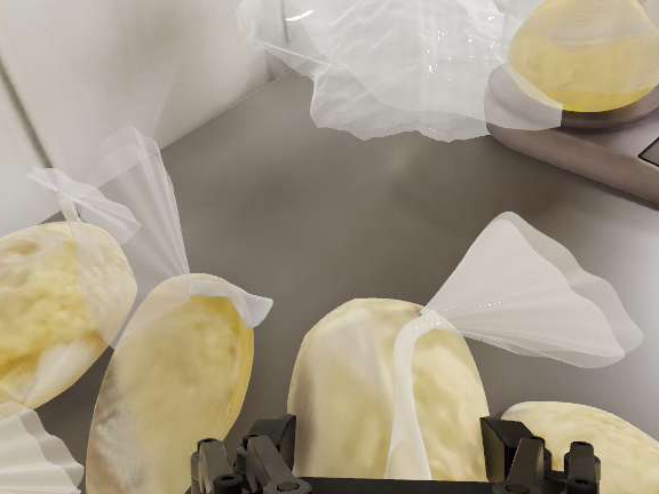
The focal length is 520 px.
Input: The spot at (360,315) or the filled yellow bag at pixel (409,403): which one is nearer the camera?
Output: the filled yellow bag at pixel (409,403)
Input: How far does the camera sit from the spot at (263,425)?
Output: about 0.187 metres
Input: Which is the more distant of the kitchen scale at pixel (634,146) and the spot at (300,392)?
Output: the kitchen scale at pixel (634,146)
